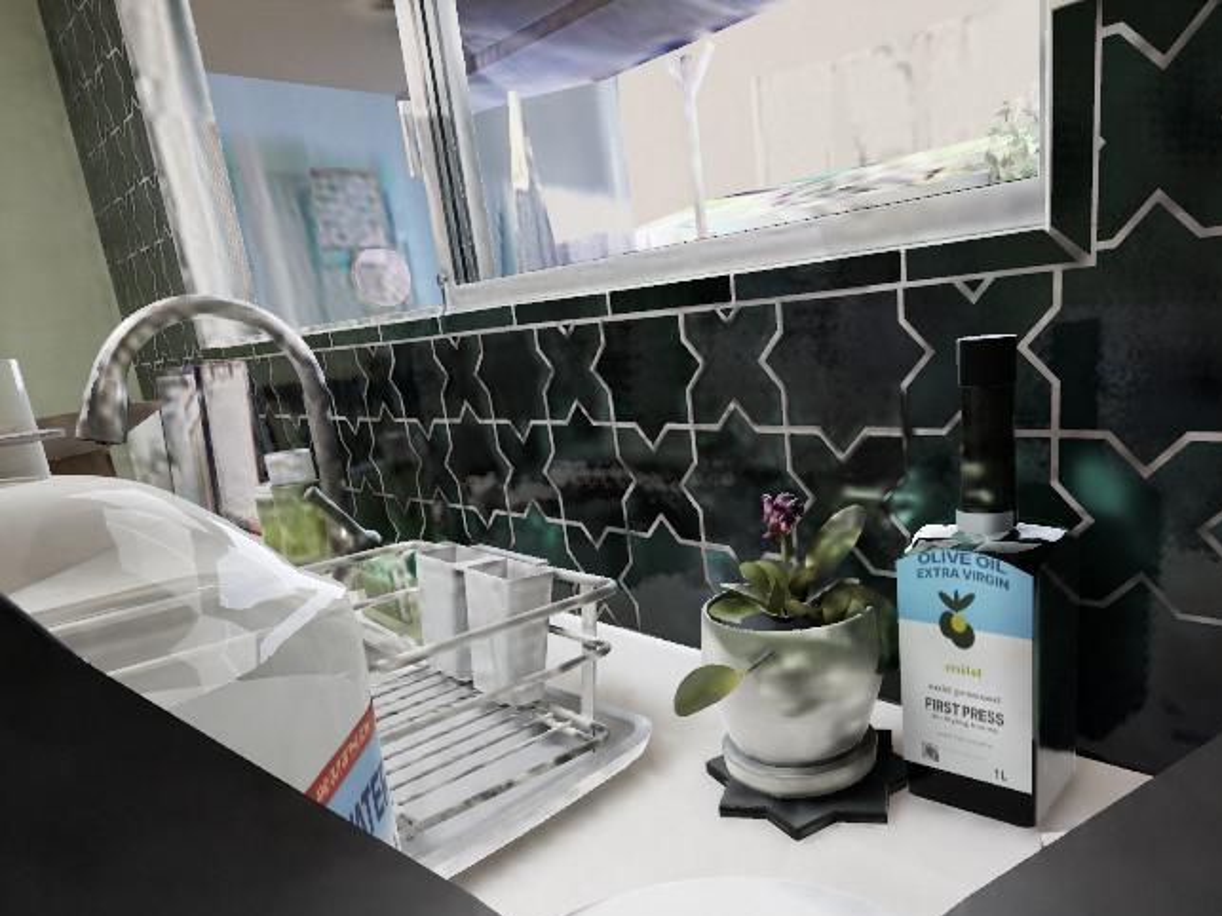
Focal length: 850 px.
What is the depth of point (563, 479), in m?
0.892
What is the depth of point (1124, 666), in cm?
52.8
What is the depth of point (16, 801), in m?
0.027
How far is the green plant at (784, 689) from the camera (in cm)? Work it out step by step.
Real size ≈ 17.5 cm
Edge pixels: (758, 792), (829, 519)
Apparent size = sqrt((829 - 758)^2 + (792 - 519)^2) = 282 px
Depth = focal length * real size / apparent size = 850 * 17.5 / 282 = 52.7 cm
